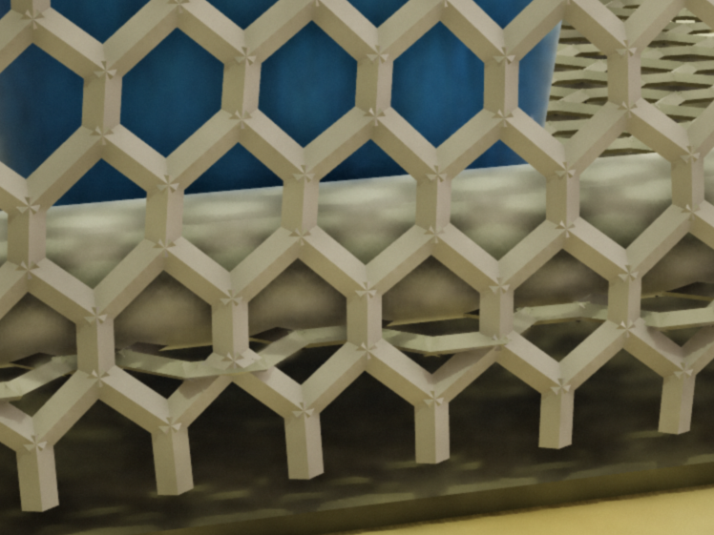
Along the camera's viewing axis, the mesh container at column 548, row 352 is 51cm out.
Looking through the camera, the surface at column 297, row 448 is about 42cm away.
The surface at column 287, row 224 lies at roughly 41cm from the camera.
